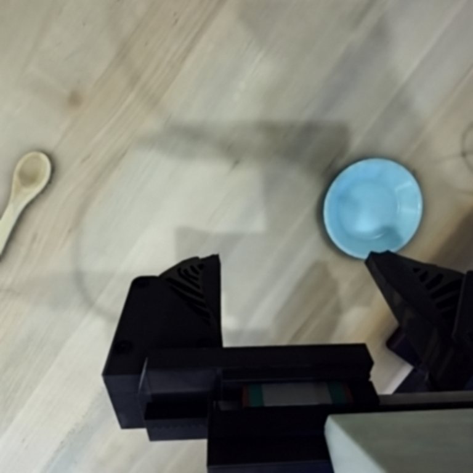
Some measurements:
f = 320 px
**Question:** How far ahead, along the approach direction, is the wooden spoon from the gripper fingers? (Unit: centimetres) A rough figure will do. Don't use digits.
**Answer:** eight centimetres

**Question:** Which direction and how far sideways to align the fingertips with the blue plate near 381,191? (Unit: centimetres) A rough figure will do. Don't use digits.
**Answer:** eight centimetres right

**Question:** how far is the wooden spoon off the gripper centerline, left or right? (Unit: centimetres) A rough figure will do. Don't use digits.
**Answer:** nineteen centimetres left

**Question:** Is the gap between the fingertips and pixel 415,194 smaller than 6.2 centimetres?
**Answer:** no

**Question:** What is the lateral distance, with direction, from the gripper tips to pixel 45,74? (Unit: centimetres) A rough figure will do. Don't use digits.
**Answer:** seventeen centimetres left

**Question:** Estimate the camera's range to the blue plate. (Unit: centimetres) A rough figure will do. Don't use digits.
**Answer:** twenty-six centimetres

